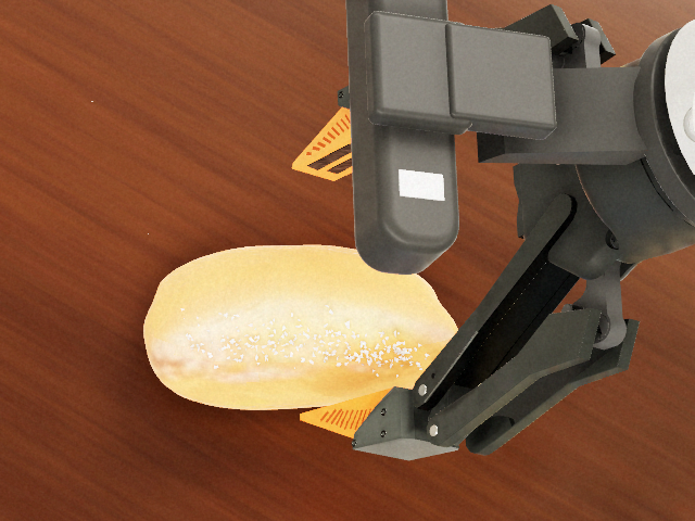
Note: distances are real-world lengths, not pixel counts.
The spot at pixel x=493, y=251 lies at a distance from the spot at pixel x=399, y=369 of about 10.6 cm.
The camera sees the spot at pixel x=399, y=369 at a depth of 108.1 cm.
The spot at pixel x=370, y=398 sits 102.4 cm from the camera.
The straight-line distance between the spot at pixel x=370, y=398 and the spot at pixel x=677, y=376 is 19.1 cm.
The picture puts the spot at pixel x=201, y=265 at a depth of 110.4 cm.
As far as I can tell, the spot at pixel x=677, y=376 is 114.7 cm from the camera.
